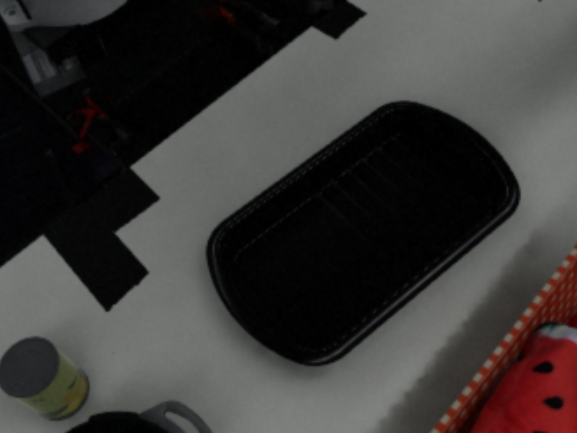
Q: I need the depth offset of the black baking tray @ x=373, y=180 relative to the red watermelon plush @ x=537, y=416, please.
A. 5.9 inches
B. 8.6 inches
C. 12.6 inches
A: B
Q: Please report the distance between the lens and the small can @ x=39, y=379.
A. 10.8 inches
B. 18.5 inches
A: B
Q: What is the depth value of the spot at x=352, y=164?
A. 10.3 inches
B. 36.2 inches
C. 23.8 inches
D. 15.6 inches
A: C
Q: Length of the straight line joining the small can @ x=39, y=379 and the red watermelon plush @ x=537, y=416?
A. 12.7 inches
B. 8.1 inches
A: A
